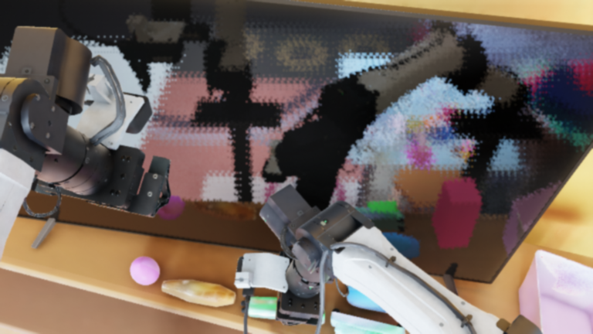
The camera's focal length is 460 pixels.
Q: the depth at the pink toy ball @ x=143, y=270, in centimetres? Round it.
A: 80
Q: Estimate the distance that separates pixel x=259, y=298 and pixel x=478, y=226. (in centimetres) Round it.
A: 37
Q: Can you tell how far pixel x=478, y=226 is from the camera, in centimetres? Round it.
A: 70
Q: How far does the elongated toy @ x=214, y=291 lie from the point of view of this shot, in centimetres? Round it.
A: 80
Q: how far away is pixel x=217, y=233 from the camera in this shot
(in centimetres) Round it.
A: 83
